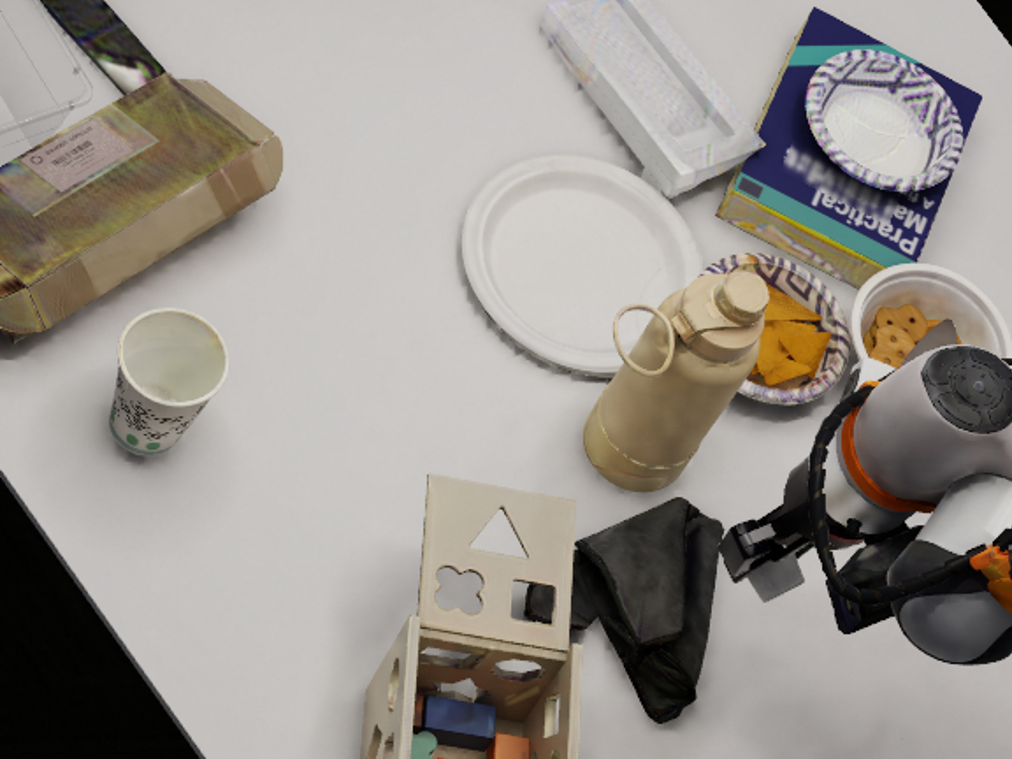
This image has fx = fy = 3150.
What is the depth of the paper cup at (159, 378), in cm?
250.2
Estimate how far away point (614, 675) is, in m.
2.582
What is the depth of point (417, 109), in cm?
280.9
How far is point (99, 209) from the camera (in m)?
2.569
